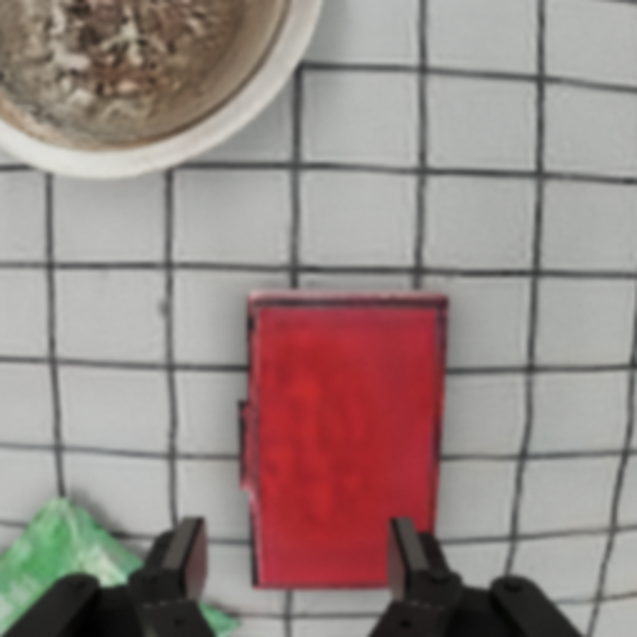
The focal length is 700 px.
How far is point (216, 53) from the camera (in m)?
0.246
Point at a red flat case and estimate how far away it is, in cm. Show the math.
Location: (328, 448)
Opposite edges: (240, 439), (441, 439)
Size in pixels = 441 − 240 = 201 px
True size ≈ 7.5 cm
Distance = focal length × true size ÷ size in pixels = 700 × 7.5 ÷ 201 = 26.1 cm
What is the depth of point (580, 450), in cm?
27.3
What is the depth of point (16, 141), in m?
0.205
